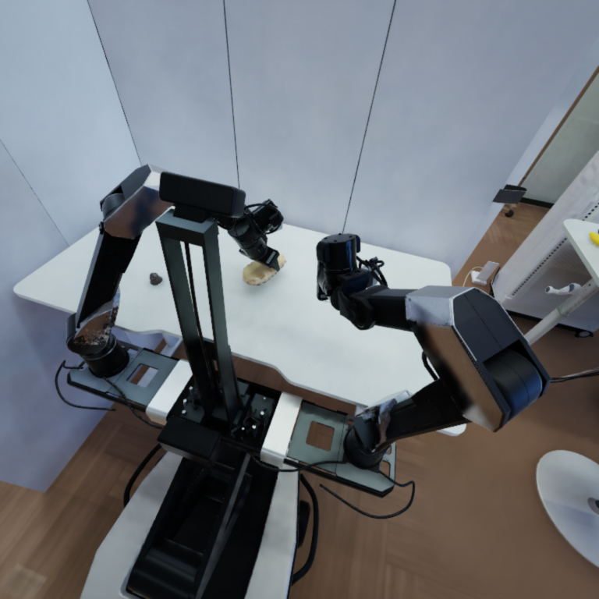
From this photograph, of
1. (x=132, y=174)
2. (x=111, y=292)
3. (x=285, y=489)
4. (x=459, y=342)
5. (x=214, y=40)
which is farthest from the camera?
(x=285, y=489)

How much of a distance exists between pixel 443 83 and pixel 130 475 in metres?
1.649

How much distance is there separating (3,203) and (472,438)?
1.904 m

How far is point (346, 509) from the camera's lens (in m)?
1.119

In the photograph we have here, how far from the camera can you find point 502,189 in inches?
31.02

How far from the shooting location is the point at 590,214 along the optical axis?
131.6 centimetres

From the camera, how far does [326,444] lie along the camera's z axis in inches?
50.11

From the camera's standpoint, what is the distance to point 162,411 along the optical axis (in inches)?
26.07

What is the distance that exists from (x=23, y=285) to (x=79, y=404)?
57.6cm

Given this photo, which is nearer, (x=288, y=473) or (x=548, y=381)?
(x=548, y=381)

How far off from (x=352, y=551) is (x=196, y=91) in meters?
1.626

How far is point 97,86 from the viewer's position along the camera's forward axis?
0.851m

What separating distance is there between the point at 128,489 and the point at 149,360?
0.544 metres

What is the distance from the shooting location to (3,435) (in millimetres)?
862

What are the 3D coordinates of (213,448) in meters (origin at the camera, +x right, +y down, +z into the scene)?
(-0.187, 0.324, 0.616)

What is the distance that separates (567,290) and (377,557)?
133.7cm

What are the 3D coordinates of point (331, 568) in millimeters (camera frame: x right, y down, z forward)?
(112, 950, 1003)

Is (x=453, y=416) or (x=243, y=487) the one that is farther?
(x=243, y=487)

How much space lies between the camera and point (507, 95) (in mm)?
651

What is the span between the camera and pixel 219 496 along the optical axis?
0.869 metres

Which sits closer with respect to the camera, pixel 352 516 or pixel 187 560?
pixel 187 560

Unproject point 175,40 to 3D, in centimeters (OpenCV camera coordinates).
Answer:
(-33.5, -69.9, 76.5)

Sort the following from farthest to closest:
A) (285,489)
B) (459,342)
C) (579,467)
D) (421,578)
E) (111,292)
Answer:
(579,467) → (421,578) → (285,489) → (111,292) → (459,342)
